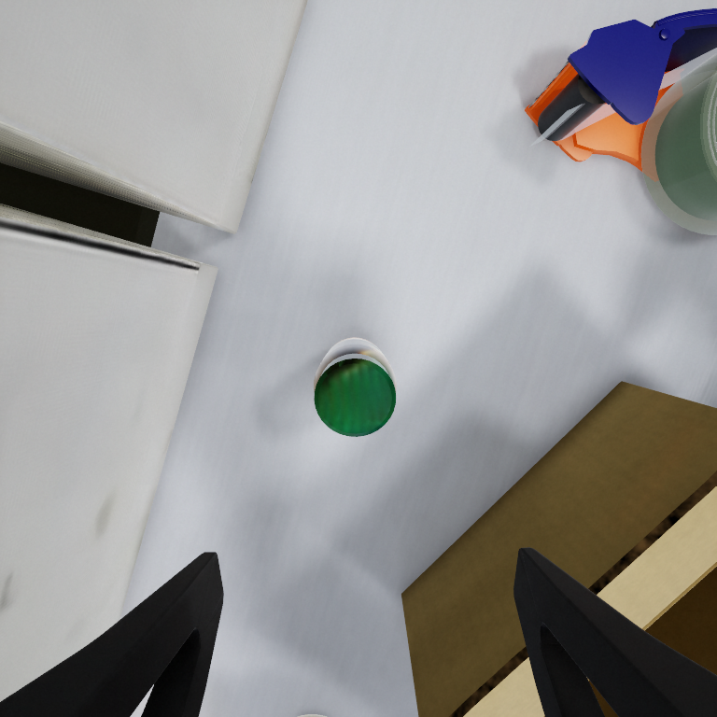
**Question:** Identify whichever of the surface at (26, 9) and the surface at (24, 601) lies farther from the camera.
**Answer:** Farther: the surface at (24, 601)

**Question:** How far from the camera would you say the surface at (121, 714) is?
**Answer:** About 63 millimeters from the camera.

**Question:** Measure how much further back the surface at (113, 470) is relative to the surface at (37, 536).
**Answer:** The surface at (113, 470) is farther by 45 millimeters.

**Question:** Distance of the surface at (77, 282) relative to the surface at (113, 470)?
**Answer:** That's roughly 106 millimeters.

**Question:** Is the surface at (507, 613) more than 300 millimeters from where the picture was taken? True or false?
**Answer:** false

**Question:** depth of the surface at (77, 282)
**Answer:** Roughly 149 millimeters.

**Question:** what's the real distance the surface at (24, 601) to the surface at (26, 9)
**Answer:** Just about 196 millimeters.

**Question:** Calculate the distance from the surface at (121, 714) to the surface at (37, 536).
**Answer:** It comes to 140 millimeters.

